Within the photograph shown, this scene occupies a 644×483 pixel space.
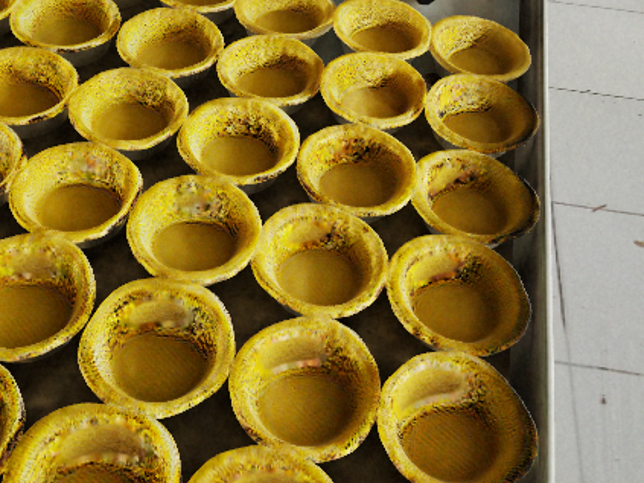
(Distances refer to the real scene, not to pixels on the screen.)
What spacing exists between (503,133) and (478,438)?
194 millimetres

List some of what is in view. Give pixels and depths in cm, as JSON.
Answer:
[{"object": "yellow tart shell", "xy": [478, 40], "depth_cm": 47.5}]

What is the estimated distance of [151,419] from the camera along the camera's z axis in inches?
10.91

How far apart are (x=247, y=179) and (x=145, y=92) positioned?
0.304 ft

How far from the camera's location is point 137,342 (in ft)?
1.034

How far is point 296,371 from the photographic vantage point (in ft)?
1.037

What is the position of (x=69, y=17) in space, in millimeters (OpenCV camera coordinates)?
(-158, -140, 445)

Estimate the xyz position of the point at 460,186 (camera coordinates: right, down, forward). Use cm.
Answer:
(7.5, -3.0, 39.6)

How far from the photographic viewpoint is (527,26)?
0.498 meters

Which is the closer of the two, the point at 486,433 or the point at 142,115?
the point at 486,433

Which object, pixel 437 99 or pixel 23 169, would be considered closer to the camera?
pixel 23 169

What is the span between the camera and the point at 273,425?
0.982 ft

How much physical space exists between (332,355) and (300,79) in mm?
189

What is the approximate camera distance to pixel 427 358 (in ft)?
1.012

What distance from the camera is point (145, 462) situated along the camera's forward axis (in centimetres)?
27.9

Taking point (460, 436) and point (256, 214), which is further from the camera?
point (256, 214)

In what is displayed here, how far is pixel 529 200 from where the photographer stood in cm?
37.5

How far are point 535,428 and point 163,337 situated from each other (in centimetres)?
16.1
